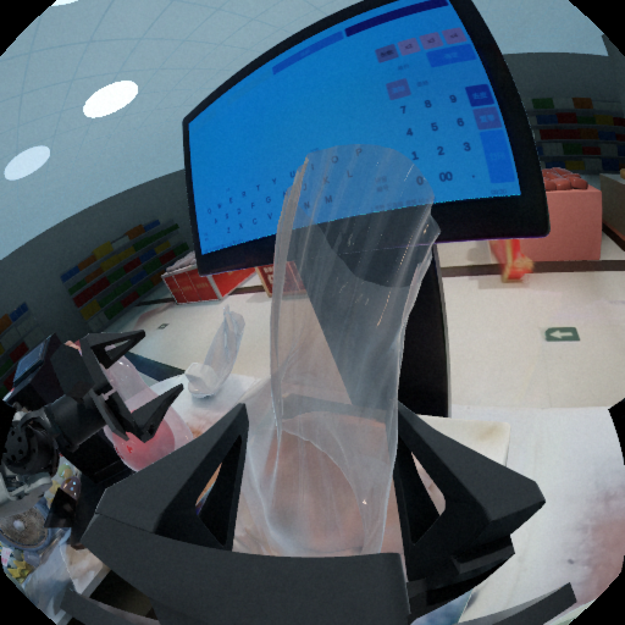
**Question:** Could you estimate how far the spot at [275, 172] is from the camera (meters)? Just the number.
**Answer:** 0.238

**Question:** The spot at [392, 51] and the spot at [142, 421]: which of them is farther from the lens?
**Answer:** spot at [142, 421]

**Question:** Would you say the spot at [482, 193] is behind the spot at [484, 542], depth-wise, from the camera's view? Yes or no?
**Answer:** Yes.

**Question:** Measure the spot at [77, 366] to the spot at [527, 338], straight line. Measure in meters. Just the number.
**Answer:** 2.035

